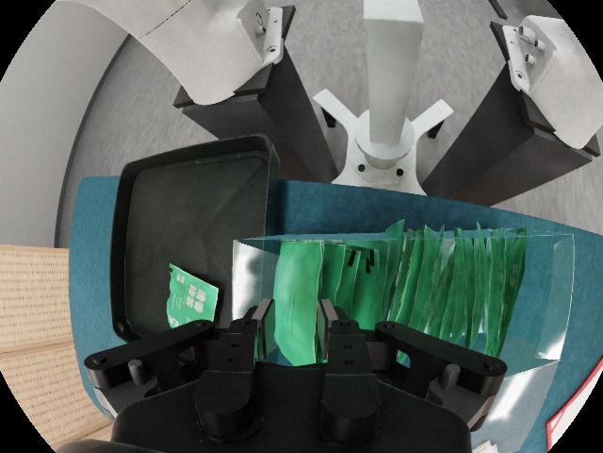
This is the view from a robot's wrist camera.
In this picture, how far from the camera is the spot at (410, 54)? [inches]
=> Approx. 9.5 inches
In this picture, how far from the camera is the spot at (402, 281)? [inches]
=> Approx. 4.8 inches
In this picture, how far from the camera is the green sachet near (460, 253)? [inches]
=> Approx. 4.7 inches
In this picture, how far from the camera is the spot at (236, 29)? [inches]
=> Approx. 7.4 inches
